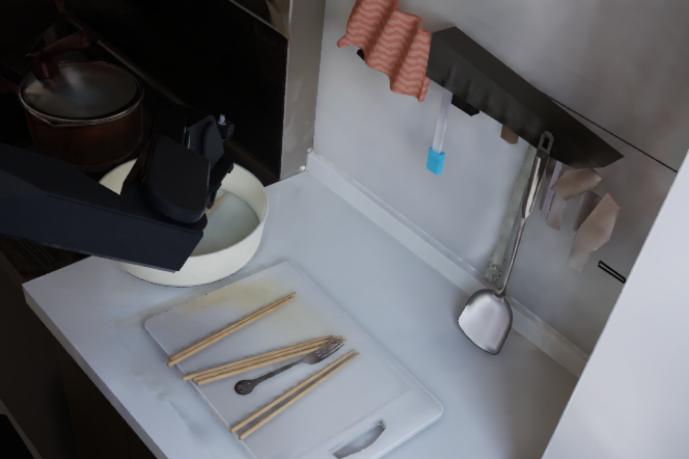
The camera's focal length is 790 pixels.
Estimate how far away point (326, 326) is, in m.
1.268
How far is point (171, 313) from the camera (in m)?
1.238
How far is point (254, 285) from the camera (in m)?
1.312
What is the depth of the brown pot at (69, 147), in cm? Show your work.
Actual size ~ 18.7 cm
Edge pixels: (30, 133), (142, 128)
Size in the image = sqrt((142 - 30)**2 + (133 - 128)**2) = 112 px
Depth = focal length * actual size / size in the image = 790 * 18.7 / 112 = 131.9 cm
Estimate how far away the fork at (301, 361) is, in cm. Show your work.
Actual size ~ 17.8 cm
Edge pixels: (235, 391), (340, 344)
Size in the image = sqrt((340 - 235)**2 + (391 - 344)**2) = 115 px
Depth = focal length * actual size / size in the image = 790 * 17.8 / 115 = 122.3 cm
